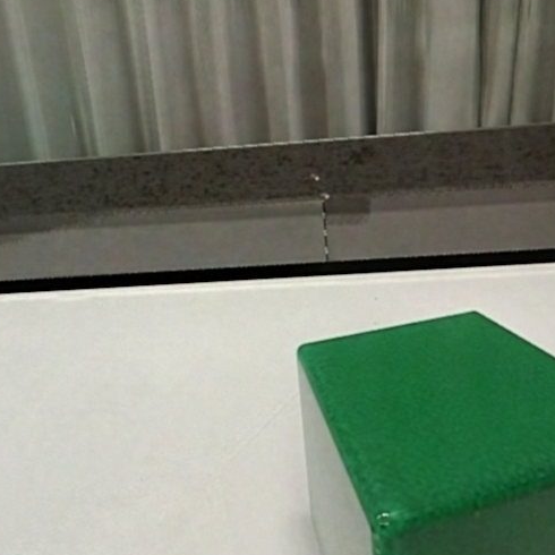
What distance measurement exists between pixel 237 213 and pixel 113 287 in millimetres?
125

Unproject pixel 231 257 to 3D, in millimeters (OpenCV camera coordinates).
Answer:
(-33, -18, 307)

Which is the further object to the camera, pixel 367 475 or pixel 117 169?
pixel 117 169

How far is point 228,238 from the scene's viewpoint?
0.991 ft

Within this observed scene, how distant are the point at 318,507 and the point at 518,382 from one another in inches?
1.96

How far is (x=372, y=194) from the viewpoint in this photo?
0.260 metres

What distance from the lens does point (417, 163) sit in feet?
0.819

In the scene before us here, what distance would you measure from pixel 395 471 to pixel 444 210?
0.832 ft

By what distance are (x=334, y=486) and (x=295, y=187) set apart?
217 millimetres

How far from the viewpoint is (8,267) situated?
0.332 meters

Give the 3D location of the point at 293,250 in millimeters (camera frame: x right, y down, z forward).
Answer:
(14, -23, 299)

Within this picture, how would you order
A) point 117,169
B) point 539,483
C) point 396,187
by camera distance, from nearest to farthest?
point 539,483
point 396,187
point 117,169

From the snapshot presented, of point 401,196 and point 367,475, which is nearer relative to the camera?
point 367,475

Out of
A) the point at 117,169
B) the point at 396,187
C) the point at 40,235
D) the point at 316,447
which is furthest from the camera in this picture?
the point at 40,235

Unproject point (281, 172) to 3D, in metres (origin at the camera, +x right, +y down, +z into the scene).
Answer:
(0.004, -0.073, 0.263)

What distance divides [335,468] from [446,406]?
21 millimetres

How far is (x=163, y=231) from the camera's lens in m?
0.307

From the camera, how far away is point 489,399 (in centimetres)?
6.8

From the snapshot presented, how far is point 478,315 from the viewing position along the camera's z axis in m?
0.097

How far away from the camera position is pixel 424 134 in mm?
243

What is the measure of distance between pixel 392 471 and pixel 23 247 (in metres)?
0.344

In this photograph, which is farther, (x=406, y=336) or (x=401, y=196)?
(x=401, y=196)

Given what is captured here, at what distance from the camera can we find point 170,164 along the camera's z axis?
0.889 feet
